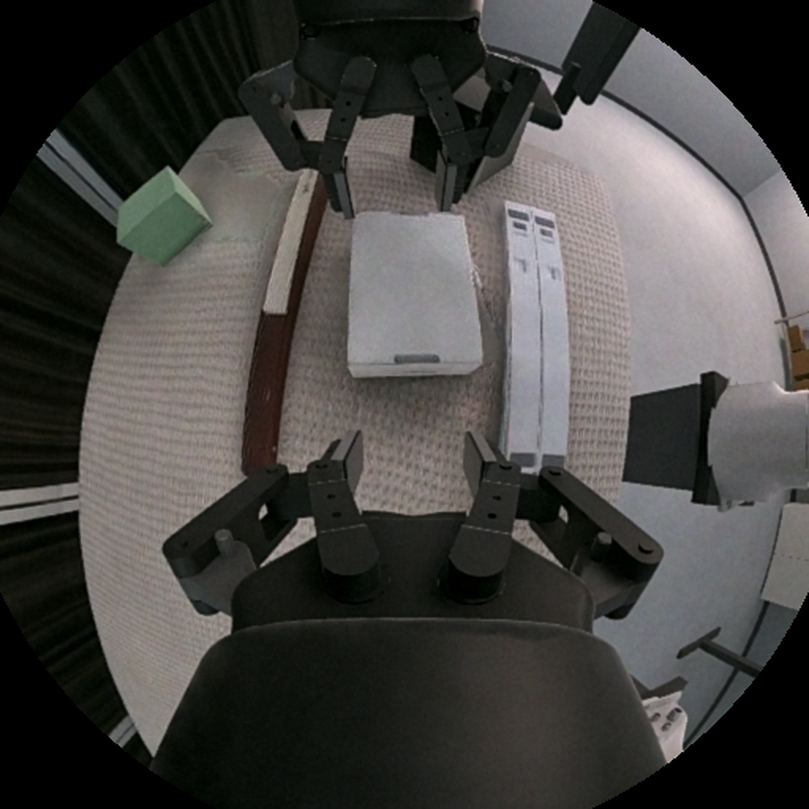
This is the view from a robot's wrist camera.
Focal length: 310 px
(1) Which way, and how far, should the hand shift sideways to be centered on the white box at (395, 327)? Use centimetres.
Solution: Left: 1.2 cm.
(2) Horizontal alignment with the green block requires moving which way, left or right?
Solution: Left.
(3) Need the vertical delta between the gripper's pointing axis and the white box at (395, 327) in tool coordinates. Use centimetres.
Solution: Up: 5.8 cm.
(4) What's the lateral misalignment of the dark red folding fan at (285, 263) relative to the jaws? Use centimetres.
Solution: Left: 10.8 cm.
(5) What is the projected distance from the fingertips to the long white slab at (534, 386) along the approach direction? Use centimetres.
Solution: 9.2 cm.
